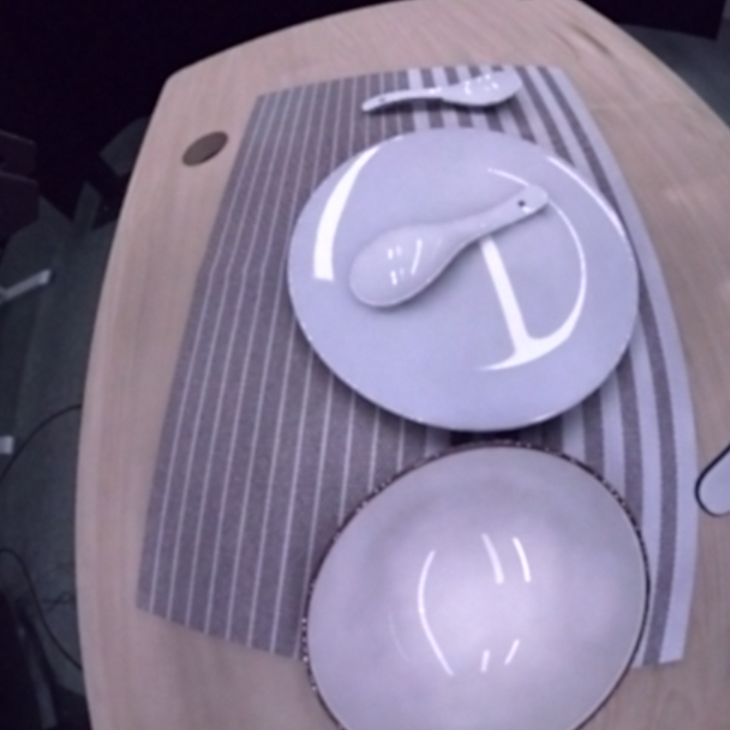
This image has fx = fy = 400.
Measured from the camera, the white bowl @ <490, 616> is 14.8 centimetres away.
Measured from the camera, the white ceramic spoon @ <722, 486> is 7.3 centimetres away.
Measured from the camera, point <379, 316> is 20.7 centimetres away.
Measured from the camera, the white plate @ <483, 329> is 19.6 centimetres away.
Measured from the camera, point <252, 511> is 19.0 centimetres away.
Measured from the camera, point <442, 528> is 16.2 centimetres away.
